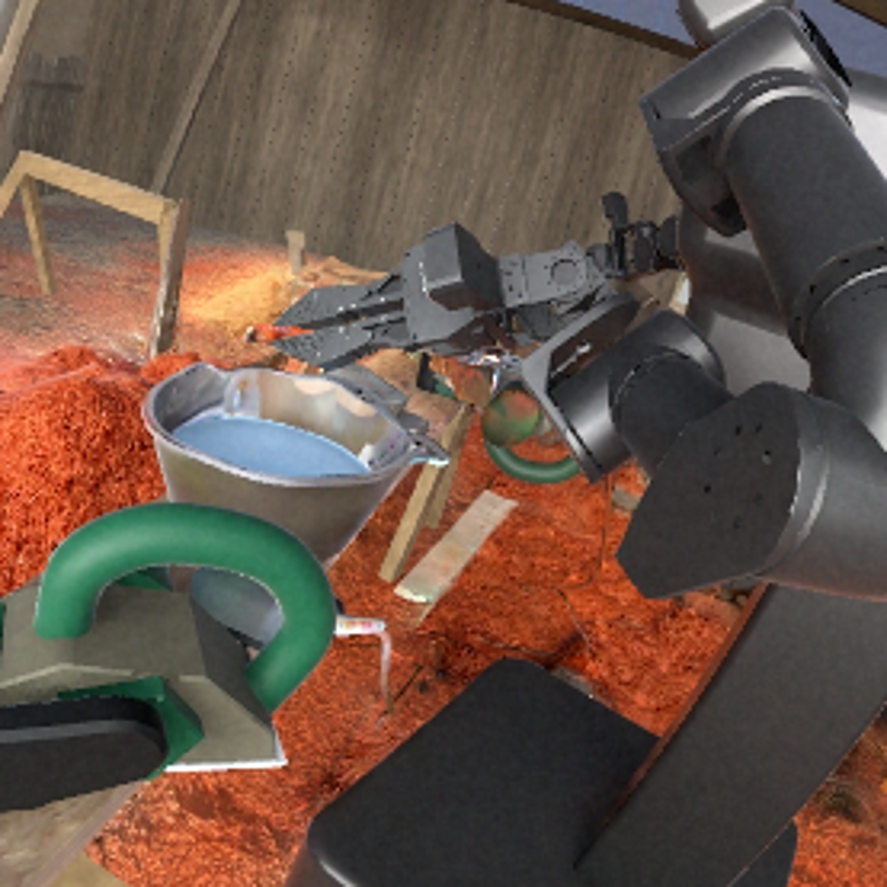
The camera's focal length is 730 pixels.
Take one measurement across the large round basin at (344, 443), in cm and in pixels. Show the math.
Physical span ~ 22.7 cm
Opposite edges: (144, 393), (386, 491)
Apparent span = sqrt((386 - 144)**2 + (491 - 393)**2) = 261 px
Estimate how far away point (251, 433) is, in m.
0.716
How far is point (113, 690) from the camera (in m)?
0.328
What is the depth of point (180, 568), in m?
0.557
